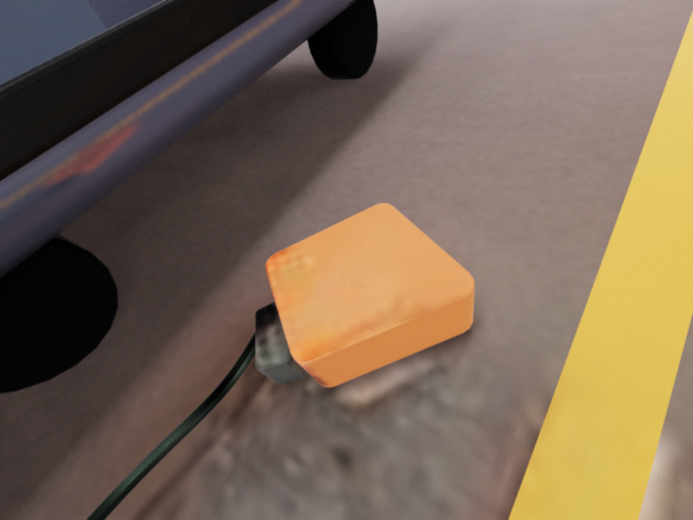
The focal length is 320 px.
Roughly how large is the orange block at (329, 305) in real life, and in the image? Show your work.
Physical size ≈ 12.7 cm
Edge pixels: (255, 337), (450, 255)
Apparent size = sqrt((450 - 255)^2 + (337 - 255)^2) = 212 px
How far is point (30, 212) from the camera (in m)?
0.174
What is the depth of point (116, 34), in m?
0.174
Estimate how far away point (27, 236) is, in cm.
18.0
